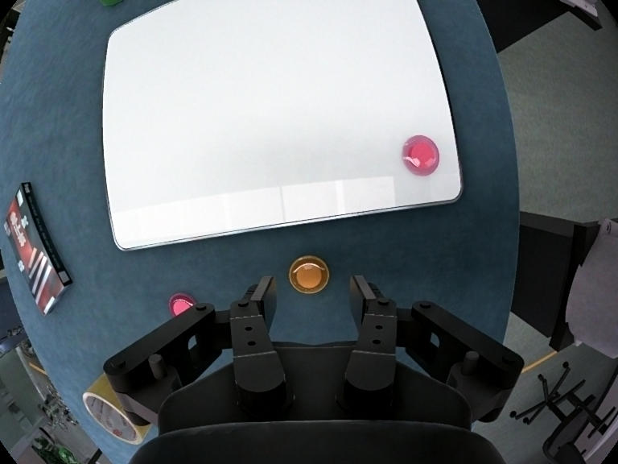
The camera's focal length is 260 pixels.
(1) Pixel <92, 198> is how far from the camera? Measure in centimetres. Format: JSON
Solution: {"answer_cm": 18.7}
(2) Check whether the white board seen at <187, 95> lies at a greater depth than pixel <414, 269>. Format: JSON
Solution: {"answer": false}
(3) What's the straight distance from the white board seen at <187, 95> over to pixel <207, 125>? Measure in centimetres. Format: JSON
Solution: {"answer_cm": 3.3}
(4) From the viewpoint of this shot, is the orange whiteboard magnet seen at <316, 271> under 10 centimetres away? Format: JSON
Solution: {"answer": false}
